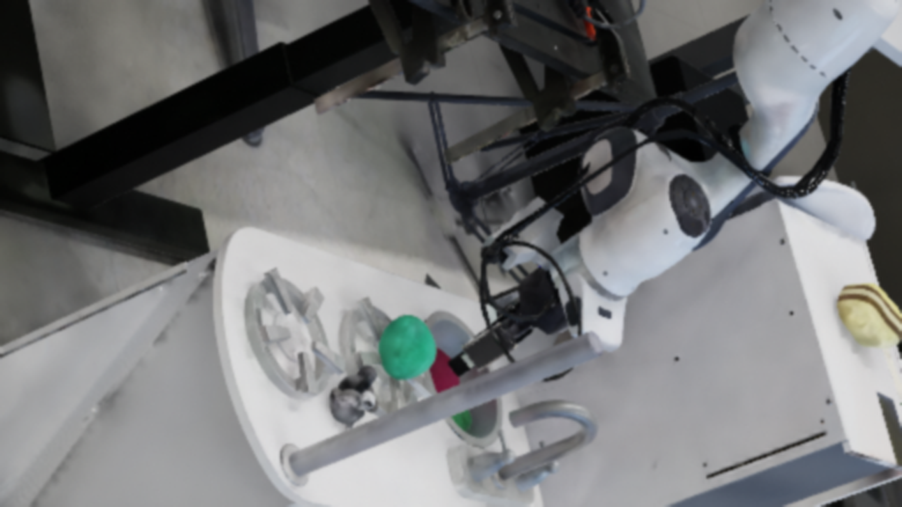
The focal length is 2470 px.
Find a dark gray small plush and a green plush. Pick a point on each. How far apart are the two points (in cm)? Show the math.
Dark gray small plush: at (347, 393), depth ~ 254.8 cm
Green plush: at (414, 342), depth ~ 262.5 cm
Offset across the image ~ 8.4 cm
Depth offset = 262.5 - 254.8 = 7.7 cm
Distance = sqrt(offset across the image**2 + depth offset**2) = sqrt(8.4**2 + 7.7**2) = 11.4 cm
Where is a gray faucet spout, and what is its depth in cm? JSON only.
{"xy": [518, 465], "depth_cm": 275.9}
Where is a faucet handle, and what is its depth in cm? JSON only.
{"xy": [481, 469], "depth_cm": 272.3}
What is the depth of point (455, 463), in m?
2.722
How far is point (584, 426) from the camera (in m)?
2.694
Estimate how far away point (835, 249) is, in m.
2.911
